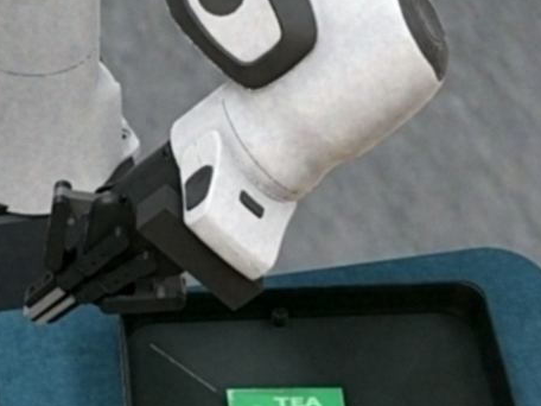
In terms of distance from the camera, does the spot at pixel column 456, row 302 exceed the spot at pixel column 108, row 239?
a: Yes
b: No
a: Yes

In terms of distance from the camera, does the spot at pixel column 282, row 58 exceed the spot at pixel column 431, row 223?
a: Yes
b: No
b: No

In terms of distance from the camera, does the spot at pixel column 326, row 222 exceed the spot at pixel column 374, row 322?
a: No
b: Yes
b: Yes

I want to know how far the spot at pixel column 456, row 302 is from the spot at pixel column 193, row 328.
a: 22 centimetres
b: 52 centimetres
c: 81 centimetres
d: 34 centimetres
a: 22 centimetres

